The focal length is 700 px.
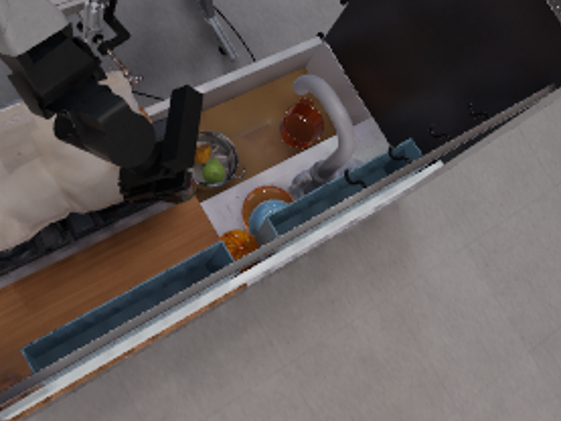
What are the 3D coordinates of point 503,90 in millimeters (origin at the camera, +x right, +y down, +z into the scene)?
(283, -154, 869)

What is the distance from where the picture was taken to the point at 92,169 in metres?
0.96

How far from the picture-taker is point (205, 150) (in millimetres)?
1121

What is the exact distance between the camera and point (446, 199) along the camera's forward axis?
69.69 inches

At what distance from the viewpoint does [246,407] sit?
1.50 m

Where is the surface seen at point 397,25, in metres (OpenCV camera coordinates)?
(0.169, -0.265, 0.988)

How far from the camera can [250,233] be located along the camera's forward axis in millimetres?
1026

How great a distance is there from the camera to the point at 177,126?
30.22 inches

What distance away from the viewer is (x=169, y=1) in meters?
1.70

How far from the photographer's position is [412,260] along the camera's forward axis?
1.70 meters

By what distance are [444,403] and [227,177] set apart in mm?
828

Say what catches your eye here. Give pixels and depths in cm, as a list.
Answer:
- faucet spout (329,94): 90.5 cm
- reddish-orange translucent pot (302,134): 121.7 cm

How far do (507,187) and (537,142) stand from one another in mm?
182

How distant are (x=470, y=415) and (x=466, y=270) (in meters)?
0.35
